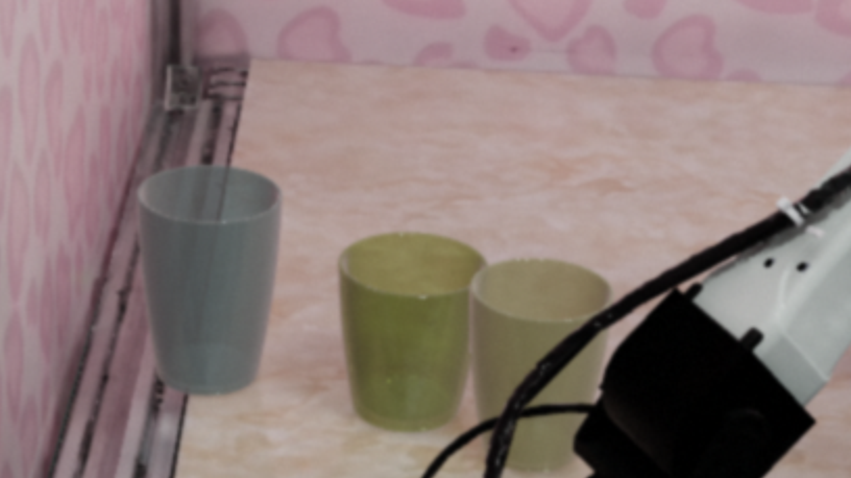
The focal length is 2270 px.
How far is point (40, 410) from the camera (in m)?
1.310
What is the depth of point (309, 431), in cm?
125.5
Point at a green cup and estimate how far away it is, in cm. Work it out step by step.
Pixel: (384, 368)
Edge pixels: (412, 231), (412, 431)
Span in pixels = 431 - 231 = 200 px
Real span ≈ 11.4 cm
Depth = focal length · real span / span in pixels = 2270 · 11.4 / 200 = 129.4 cm
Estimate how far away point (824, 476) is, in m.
1.252
